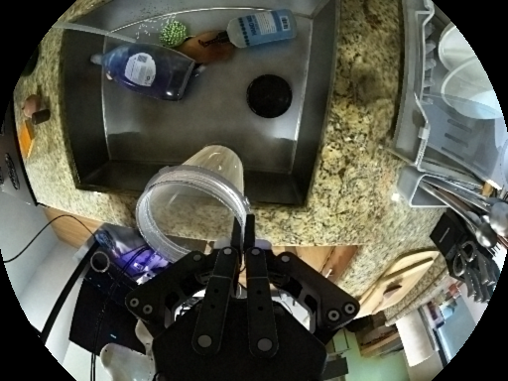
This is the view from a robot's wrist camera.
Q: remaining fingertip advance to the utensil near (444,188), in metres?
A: 0.027 metres.
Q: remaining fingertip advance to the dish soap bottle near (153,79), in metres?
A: 0.226 metres.
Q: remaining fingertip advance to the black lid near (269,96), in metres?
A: 0.281 metres.
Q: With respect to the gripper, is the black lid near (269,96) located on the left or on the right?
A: Right.
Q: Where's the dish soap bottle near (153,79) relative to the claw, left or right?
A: Left.
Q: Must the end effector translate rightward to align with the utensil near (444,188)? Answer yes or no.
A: Yes.
